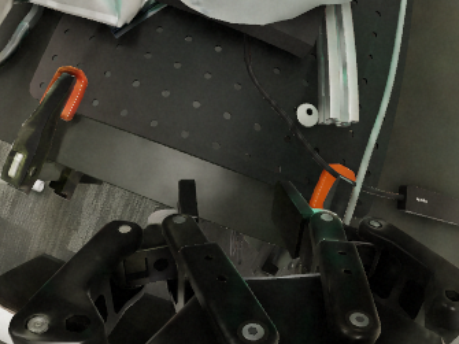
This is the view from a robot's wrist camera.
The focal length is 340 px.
### Given the gripper's current pointing direction, how far ahead of the fingertips is point (200, 114) in centimeters?
I'd say 11.2 cm.

### Up or down relative to the camera picture to get the arm pointing at point (200, 114)?
Shift up.

